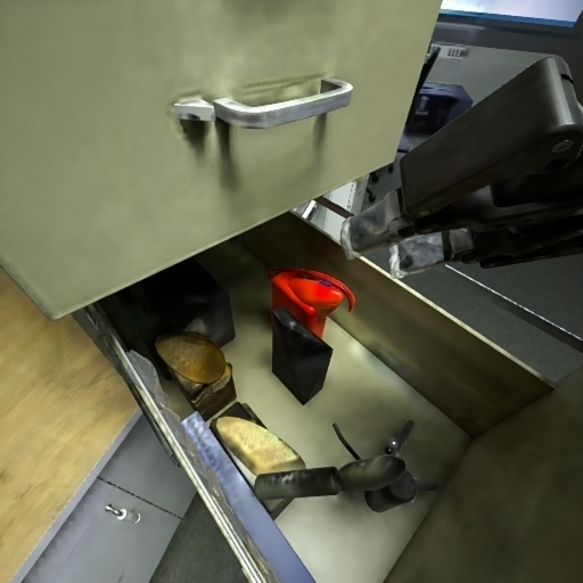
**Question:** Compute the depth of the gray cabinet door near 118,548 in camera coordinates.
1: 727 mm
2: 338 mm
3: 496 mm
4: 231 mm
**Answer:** 1

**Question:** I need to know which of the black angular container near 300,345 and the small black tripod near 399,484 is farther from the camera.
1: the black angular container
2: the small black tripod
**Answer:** 1

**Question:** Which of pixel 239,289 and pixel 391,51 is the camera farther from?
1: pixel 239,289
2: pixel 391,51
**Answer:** 1

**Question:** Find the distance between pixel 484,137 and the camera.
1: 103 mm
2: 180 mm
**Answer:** 1

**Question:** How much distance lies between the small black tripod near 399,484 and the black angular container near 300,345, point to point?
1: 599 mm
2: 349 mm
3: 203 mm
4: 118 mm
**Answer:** 3

